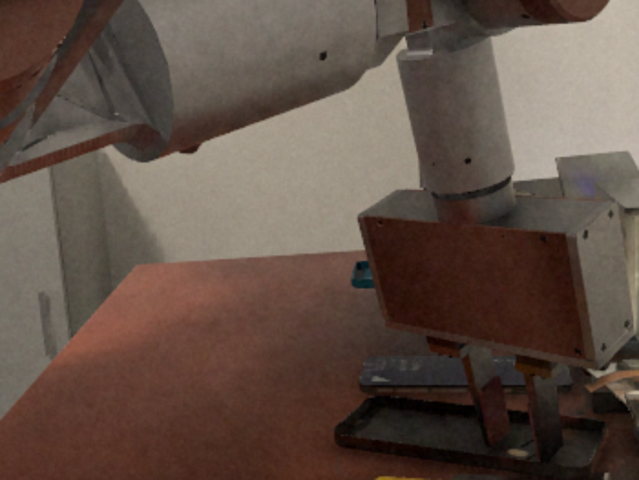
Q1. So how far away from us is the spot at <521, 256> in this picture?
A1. Roughly 51.9 centimetres from the viewpoint.

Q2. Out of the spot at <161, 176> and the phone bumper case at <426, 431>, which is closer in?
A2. Closer: the phone bumper case at <426, 431>

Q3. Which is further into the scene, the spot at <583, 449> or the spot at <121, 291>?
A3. The spot at <121, 291> is the farther one.

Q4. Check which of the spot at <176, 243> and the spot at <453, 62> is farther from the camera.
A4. The spot at <176, 243>, it's more distant.

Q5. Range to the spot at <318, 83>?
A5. The depth is 37.9 centimetres.

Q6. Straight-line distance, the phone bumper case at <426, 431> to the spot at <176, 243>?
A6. Somewhere around 186.1 centimetres.

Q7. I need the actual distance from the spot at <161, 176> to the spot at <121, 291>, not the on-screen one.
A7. 129.9 centimetres

